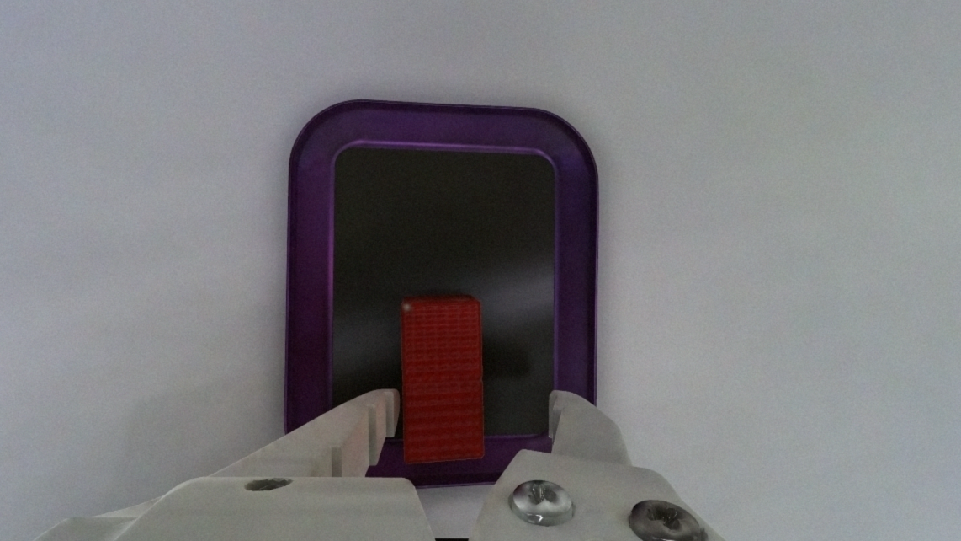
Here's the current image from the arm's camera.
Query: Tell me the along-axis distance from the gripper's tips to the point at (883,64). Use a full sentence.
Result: For the fingertips to be even with the point at (883,64), the arm must advance 0.045 meters.
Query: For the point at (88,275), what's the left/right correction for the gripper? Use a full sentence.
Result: Laterally, the point at (88,275) lies away from the gripper tips by 0.101 meters left.
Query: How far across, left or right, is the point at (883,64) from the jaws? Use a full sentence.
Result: Relative to the jaws, the side-to-side position of the point at (883,64) is 0.146 meters right.
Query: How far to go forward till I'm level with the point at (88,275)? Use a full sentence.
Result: The forward offset of the point at (88,275) from the gripper's fingertips along the gripper's axis is 0.008 meters.
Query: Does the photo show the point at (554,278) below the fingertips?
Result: No.
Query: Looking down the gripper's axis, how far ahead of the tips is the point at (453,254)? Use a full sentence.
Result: Measured along the approach axis, the fingertips are short of the point at (453,254) by 0.019 meters.
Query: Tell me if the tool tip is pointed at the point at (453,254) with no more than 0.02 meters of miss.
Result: No
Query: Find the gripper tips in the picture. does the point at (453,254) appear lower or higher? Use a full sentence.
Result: The point at (453,254) is higher in the picture.
